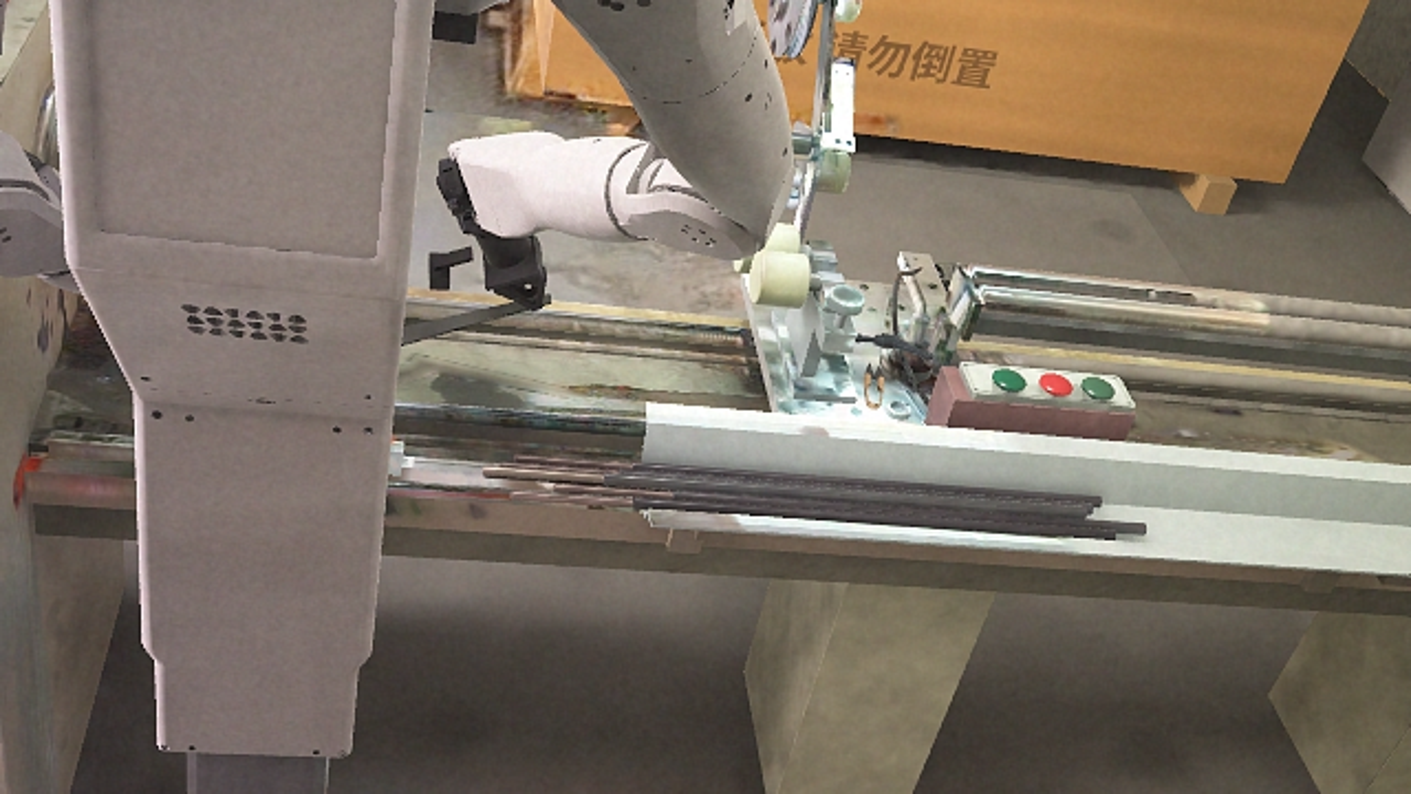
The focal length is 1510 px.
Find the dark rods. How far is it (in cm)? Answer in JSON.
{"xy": [975, 490], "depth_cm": 181.7}
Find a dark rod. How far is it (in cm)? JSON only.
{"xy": [1039, 512], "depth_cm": 179.4}
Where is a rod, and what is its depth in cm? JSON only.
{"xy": [574, 499], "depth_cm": 166.9}
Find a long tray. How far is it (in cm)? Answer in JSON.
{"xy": [1251, 508], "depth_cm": 190.8}
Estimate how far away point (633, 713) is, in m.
2.465
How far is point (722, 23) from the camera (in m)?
1.025
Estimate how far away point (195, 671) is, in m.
1.256
